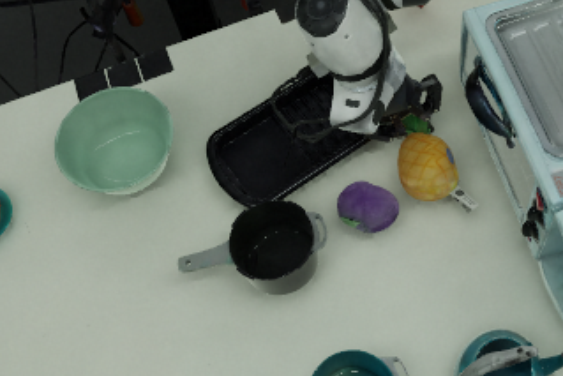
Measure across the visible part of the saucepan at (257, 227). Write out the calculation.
Actual size ≈ 11.2 cm
Edges: (246, 276), (264, 201)
Apparent size = √((264 - 246)² + (276 - 201)²) = 77 px
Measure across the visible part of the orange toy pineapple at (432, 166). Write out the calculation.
Actual size ≈ 8.4 cm
Edges: (400, 183), (453, 156)
Apparent size = √((453 - 400)² + (183 - 156)²) = 59 px
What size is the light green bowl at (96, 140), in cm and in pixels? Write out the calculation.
Actual size ≈ 16.1 cm
Edges: (55, 140), (172, 140)
Apparent size = 172 - 55 = 117 px
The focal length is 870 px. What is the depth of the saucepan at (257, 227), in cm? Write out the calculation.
Depth = focal length · actual size / apparent size = 870 · 11.2 / 77 = 126.5 cm
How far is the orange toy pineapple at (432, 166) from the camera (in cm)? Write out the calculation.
Depth = focal length · actual size / apparent size = 870 · 8.4 / 59 = 123.9 cm
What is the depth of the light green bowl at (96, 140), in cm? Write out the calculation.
Depth = focal length · actual size / apparent size = 870 · 16.1 / 117 = 119.7 cm
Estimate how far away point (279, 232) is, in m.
1.25
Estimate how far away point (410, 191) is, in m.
1.24
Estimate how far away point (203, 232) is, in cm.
125.7
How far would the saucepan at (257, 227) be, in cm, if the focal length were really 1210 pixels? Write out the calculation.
Depth = focal length · actual size / apparent size = 1210 · 11.2 / 77 = 176.0 cm
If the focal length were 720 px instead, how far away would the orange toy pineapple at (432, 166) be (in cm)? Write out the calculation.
Depth = focal length · actual size / apparent size = 720 · 8.4 / 59 = 102.5 cm
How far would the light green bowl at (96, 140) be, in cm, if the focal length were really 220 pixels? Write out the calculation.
Depth = focal length · actual size / apparent size = 220 · 16.1 / 117 = 30.3 cm
